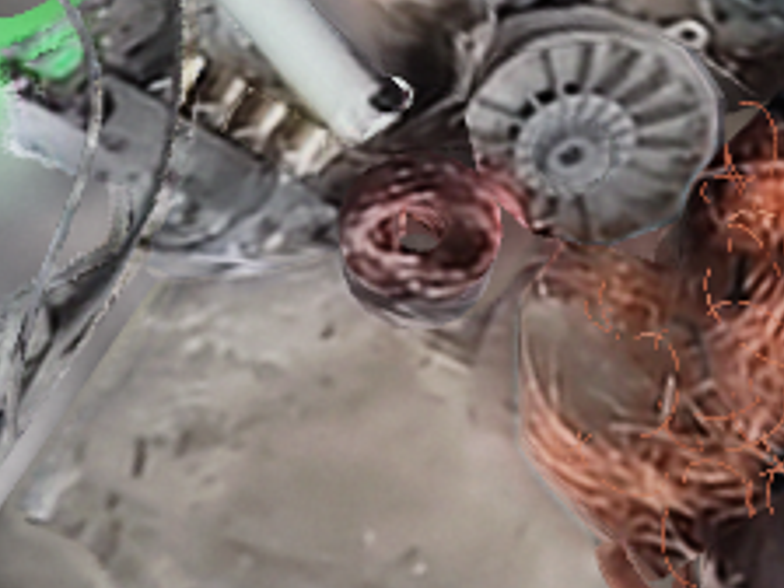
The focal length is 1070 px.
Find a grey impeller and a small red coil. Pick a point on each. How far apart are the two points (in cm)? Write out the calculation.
Grey impeller: at (544, 120), depth ≈ 36.4 cm
Small red coil: at (411, 281), depth ≈ 34.6 cm
Difference across the image ≈ 6.9 cm
Depth difference = 36.4 - 34.6 = 1.8 cm
Total distance = √(difference across the image² + depth difference²) = √(6.9² + 1.8²) = 7.1 cm
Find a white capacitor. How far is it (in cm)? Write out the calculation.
Position in the image: (341, 85)
Edge pixels: (283, 74), (332, 26)
Span in the image = √((332 - 283)² + (74 - 26)²) = 69 px
Physical span ≈ 2.5 cm
Distance from the camera = focal length × physical span / span in the image = 1070 × 2.5 / 69 = 38.8 cm
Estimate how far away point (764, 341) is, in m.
0.307
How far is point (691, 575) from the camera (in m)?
0.344
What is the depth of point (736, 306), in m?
0.322
